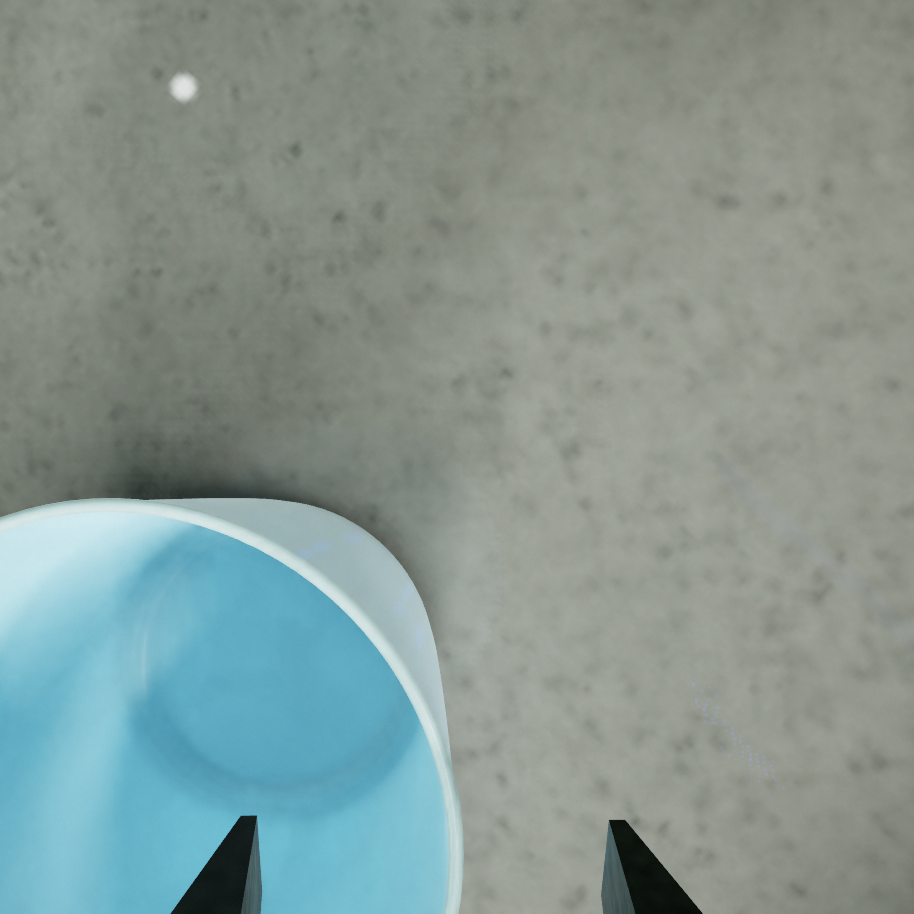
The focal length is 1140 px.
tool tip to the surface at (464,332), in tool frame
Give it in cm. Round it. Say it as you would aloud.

right: one centimetre / up: one centimetre / forward: twelve centimetres

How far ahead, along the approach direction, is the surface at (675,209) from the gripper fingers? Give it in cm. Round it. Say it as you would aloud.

twelve centimetres

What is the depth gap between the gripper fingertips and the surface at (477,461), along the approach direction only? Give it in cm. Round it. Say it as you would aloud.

eleven centimetres

